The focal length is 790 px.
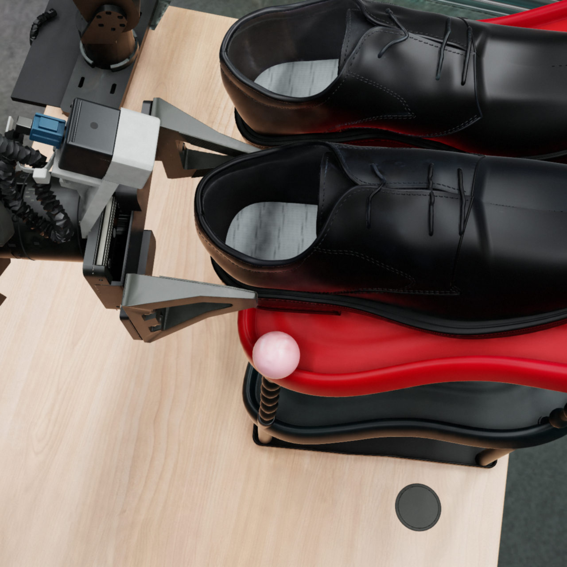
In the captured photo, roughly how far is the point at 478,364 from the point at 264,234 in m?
0.161

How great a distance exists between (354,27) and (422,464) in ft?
1.648

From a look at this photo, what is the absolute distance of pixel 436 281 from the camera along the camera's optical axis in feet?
1.482

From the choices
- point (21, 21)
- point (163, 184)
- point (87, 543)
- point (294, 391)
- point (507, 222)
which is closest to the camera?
point (507, 222)

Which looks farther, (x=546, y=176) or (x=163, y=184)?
(x=163, y=184)

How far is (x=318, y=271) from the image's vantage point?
458 millimetres

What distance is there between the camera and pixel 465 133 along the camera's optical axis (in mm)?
492

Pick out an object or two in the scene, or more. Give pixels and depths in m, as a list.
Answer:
- black leather shoe (460,270): 0.446 m

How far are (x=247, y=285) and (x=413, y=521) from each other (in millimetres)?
408

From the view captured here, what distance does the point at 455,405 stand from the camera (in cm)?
67.2

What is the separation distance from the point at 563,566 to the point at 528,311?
1.173m

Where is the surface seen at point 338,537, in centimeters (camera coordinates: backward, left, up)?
(-79.9, -5.5, -25.7)

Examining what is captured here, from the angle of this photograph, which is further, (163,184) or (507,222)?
(163,184)

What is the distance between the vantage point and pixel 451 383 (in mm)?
681

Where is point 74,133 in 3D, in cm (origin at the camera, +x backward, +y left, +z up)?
(-39.6, 10.5, 7.5)

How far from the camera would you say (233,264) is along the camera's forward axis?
1.566ft

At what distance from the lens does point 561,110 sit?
1.551 feet

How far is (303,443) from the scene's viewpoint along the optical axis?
2.359 ft
